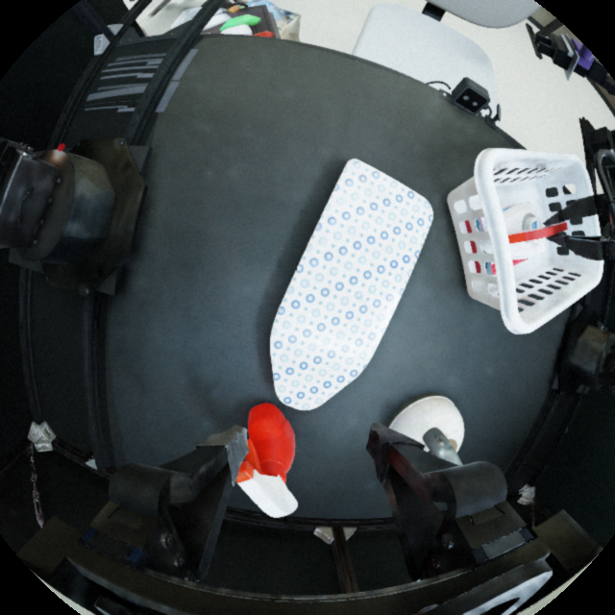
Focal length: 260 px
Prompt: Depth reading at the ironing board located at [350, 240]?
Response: Roughly 25.9 cm from the viewpoint.

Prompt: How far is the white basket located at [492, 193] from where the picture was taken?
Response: Somewhere near 18.5 cm.

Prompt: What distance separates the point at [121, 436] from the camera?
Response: About 31.2 cm.

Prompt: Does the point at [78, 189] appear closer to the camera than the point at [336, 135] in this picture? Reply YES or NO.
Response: YES

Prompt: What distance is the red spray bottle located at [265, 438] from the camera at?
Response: 26.3 cm or so.

